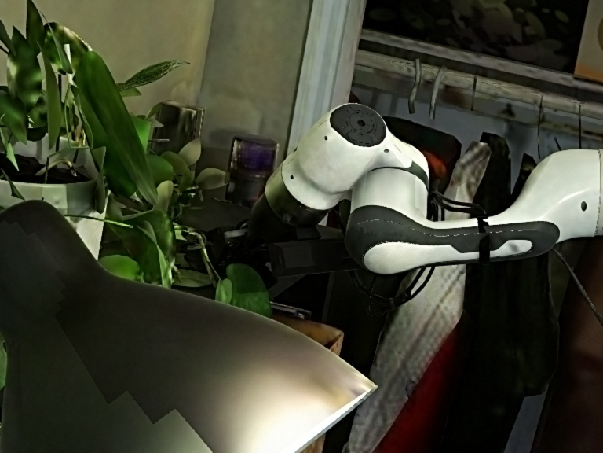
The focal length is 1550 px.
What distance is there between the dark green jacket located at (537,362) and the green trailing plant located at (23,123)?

1.61 m

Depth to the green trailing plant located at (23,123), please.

1.73 m

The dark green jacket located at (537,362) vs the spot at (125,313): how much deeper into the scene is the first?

1.96 m

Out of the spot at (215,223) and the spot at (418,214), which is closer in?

the spot at (418,214)

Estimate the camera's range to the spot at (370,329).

3.19 m

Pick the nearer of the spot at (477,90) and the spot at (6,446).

the spot at (6,446)

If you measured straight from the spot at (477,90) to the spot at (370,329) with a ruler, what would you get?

0.55 m

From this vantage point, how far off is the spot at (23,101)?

1.74 m

